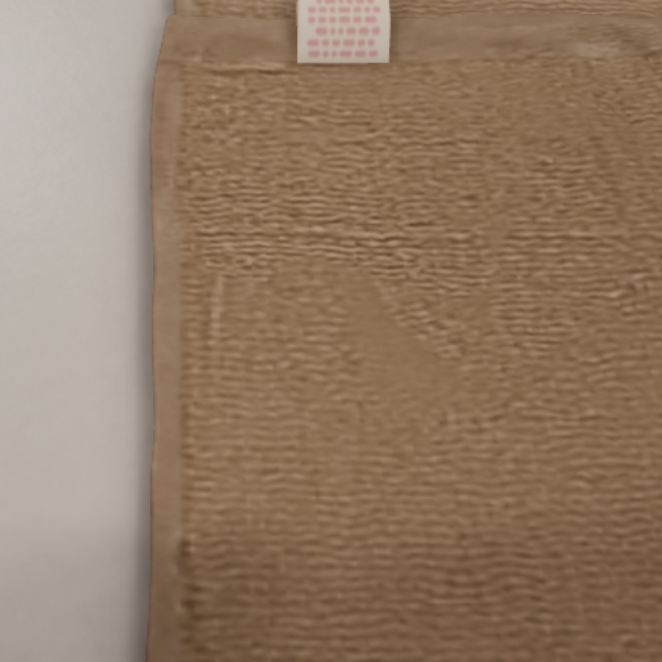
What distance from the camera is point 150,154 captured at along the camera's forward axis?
0.215 m

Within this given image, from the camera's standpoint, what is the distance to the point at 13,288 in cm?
20.3

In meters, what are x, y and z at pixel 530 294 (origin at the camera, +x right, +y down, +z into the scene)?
(0.048, -0.010, 0.216)

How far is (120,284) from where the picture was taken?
0.208 meters

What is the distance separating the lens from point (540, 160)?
0.230 metres

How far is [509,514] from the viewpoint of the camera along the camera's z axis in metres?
0.199

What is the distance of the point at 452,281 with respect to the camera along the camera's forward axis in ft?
0.706

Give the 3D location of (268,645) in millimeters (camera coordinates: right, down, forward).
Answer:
(-14, 65, 181)

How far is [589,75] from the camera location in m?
0.243

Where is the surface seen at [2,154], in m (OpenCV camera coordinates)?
(-0.092, -0.050, 0.215)

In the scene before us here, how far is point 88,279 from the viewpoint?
207mm

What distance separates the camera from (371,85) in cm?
23.3
